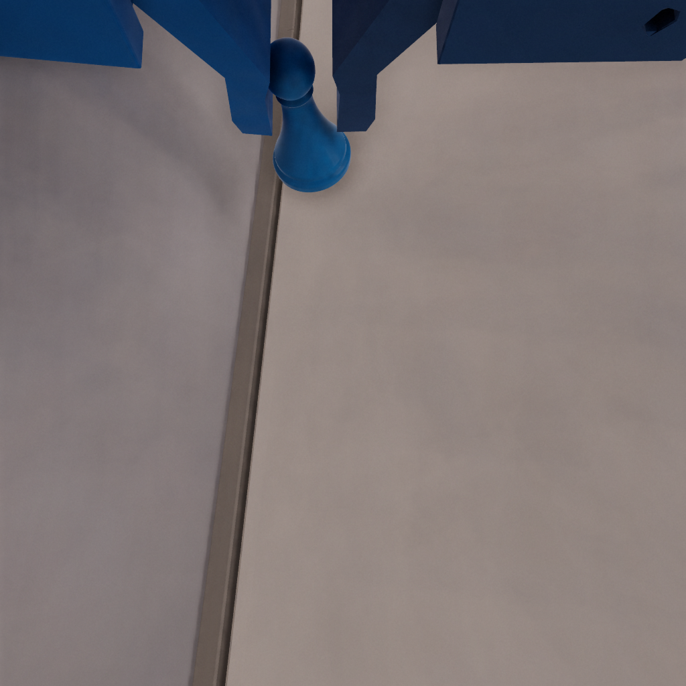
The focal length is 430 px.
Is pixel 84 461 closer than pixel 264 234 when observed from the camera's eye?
Yes

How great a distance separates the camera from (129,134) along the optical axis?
0.235 ft

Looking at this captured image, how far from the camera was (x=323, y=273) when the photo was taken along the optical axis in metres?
0.094

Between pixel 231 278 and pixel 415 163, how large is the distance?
4.7 cm

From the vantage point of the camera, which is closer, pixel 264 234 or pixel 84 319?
pixel 84 319

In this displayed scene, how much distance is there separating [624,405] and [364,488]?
0.045 m

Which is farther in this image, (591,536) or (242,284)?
(242,284)

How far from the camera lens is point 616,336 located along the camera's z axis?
0.071m

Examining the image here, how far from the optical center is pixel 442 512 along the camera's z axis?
0.238 ft

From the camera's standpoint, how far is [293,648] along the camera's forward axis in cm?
7.5

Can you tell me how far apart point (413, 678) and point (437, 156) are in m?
0.096

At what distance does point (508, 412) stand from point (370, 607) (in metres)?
0.040

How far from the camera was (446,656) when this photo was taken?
0.219ft

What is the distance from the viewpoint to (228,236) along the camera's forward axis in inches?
3.81

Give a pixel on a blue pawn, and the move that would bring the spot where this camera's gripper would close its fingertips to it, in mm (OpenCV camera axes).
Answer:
(303,157), offset (9, 7, 2)

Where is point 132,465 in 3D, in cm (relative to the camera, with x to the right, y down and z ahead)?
(-3.4, 2.0, 6.9)

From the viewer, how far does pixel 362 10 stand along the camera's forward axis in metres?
0.048

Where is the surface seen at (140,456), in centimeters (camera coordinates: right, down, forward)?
(-3.3, 1.9, 7.1)
